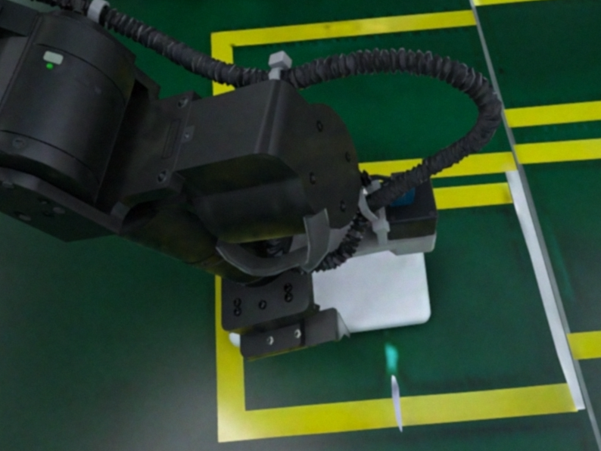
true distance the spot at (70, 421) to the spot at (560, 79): 507 mm
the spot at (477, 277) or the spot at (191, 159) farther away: The spot at (477, 277)
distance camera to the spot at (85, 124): 231 mm
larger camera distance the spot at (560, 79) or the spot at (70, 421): The spot at (560, 79)
